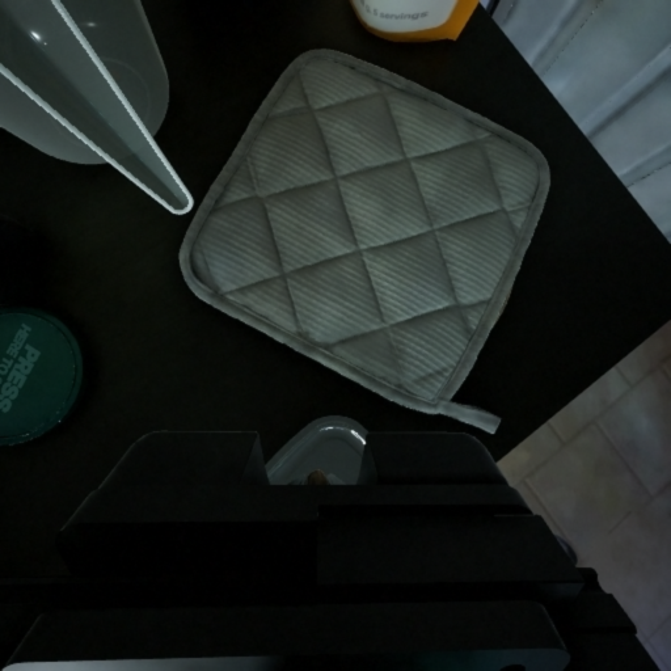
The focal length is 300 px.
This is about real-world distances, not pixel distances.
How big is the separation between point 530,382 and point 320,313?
0.526ft

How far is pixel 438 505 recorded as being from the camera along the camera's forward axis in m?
0.039

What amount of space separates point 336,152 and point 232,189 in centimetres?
7.4

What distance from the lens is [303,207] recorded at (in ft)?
0.658

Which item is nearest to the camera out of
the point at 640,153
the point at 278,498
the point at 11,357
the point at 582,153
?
the point at 278,498

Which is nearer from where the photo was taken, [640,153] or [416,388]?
[416,388]

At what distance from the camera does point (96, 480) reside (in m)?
0.197

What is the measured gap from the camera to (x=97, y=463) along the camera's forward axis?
0.649 feet

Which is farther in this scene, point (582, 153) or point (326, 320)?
point (582, 153)

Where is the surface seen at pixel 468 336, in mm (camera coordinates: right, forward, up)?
(88, 201, 0)

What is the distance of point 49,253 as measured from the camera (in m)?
0.208

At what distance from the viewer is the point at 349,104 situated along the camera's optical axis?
0.695 feet

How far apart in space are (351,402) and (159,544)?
179 mm

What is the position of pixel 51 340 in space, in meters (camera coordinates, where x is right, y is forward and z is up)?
(-0.184, 0.197, -0.003)

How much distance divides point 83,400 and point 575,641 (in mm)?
256

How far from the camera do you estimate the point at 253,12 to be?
234 millimetres

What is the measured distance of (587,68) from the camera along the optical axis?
601mm

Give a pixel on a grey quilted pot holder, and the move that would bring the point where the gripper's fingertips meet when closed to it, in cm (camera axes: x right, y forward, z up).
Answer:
(372, 160), offset (3.5, 5.6, 19.3)
